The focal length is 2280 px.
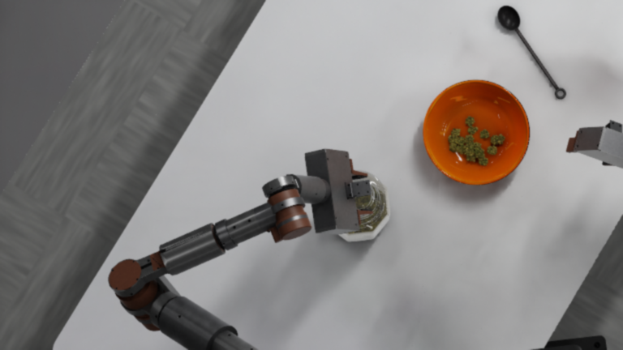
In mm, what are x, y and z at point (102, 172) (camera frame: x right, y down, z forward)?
(-471, -6, 5132)

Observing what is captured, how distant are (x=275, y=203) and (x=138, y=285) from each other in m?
0.28

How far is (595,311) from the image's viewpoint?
5.08 metres

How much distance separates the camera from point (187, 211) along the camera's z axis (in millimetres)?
4343

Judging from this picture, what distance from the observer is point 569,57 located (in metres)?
4.38

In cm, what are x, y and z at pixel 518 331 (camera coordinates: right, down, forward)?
(39.2, 29.7, 430.2)

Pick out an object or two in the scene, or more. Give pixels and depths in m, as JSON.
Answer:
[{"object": "black scoop", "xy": [509, 19], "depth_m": 4.388}, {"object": "orange bowl", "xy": [513, 124], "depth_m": 4.330}]

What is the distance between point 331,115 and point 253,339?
17.88 inches

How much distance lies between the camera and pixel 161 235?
14.227 feet

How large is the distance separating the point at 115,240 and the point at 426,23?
1071mm

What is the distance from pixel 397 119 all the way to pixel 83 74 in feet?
3.48

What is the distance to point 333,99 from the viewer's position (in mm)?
4371

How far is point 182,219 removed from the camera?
4340 millimetres

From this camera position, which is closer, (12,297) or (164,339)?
(164,339)

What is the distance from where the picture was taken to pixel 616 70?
14.350ft

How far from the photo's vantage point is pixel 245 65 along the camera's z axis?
4.38m
